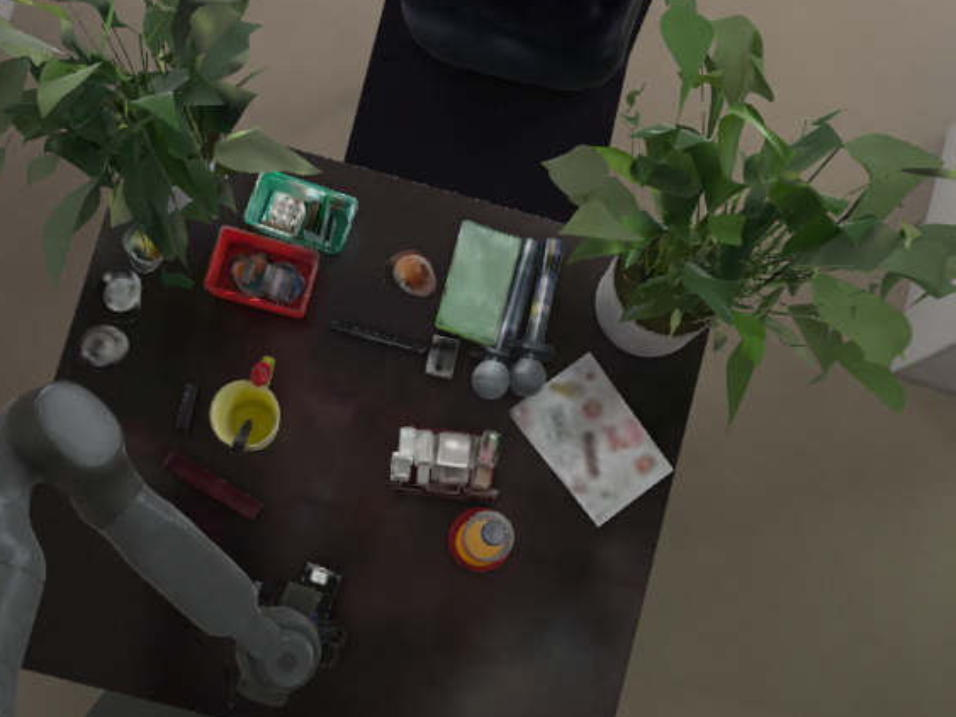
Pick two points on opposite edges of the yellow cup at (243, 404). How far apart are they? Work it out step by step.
Real span ≈ 9.1 cm
Opposite edges: (210, 408), (276, 401)
Span in the image = √((276 - 210)² + (408 - 401)²) = 66 px
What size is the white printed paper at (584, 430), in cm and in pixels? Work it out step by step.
Real span ≈ 20.5 cm
Opposite edges: (548, 382), (634, 497)
Span in the image = √((634 - 548)² + (497 - 382)²) = 144 px
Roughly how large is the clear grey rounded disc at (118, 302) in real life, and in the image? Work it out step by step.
Real span ≈ 8.0 cm
Opposite edges: (118, 268), (118, 322)
Span in the image = 322 - 268 = 54 px
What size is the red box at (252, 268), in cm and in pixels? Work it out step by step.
Real span ≈ 15.1 cm
Opposite edges: (210, 257), (312, 285)
Span in the image = √((312 - 210)² + (285 - 257)²) = 106 px
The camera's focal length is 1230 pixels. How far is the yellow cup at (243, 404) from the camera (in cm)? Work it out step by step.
Distance from the camera = focal length × real span / span in the image = 1230 × 9.1 / 66 = 169.6 cm
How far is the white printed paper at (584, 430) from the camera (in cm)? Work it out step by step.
Distance from the camera = focal length × real span / span in the image = 1230 × 20.5 / 144 = 175.1 cm
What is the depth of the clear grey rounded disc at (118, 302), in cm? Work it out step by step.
Distance from the camera = focal length × real span / span in the image = 1230 × 8.0 / 54 = 182.2 cm
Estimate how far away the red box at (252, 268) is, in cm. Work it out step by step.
Distance from the camera = focal length × real span / span in the image = 1230 × 15.1 / 106 = 175.2 cm
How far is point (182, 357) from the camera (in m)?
1.773
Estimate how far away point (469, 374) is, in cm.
177.9
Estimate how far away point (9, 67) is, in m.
1.472
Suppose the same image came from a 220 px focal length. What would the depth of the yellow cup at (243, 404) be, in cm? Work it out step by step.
Distance from the camera = focal length × real span / span in the image = 220 × 9.1 / 66 = 30.3 cm
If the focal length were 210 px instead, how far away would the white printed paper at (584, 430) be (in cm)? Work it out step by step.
Distance from the camera = focal length × real span / span in the image = 210 × 20.5 / 144 = 29.9 cm
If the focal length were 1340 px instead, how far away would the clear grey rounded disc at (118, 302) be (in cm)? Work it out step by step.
Distance from the camera = focal length × real span / span in the image = 1340 × 8.0 / 54 = 198.5 cm
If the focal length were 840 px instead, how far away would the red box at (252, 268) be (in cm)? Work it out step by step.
Distance from the camera = focal length × real span / span in the image = 840 × 15.1 / 106 = 119.7 cm
